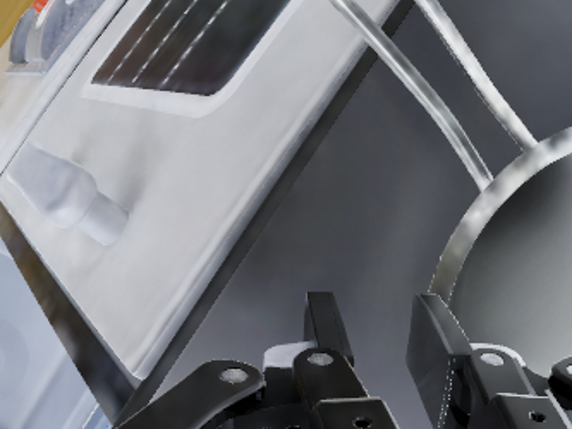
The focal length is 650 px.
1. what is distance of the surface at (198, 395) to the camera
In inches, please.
Estimated at 4.3 inches.
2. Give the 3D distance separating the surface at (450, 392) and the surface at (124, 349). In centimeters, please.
It comes to 8.6 centimeters.
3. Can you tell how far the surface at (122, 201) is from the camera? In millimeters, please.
221 millimeters from the camera.
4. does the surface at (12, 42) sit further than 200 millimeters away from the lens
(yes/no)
yes
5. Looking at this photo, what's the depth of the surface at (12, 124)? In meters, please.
Around 0.419 meters.
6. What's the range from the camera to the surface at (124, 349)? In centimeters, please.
It's roughly 16.6 centimeters from the lens.
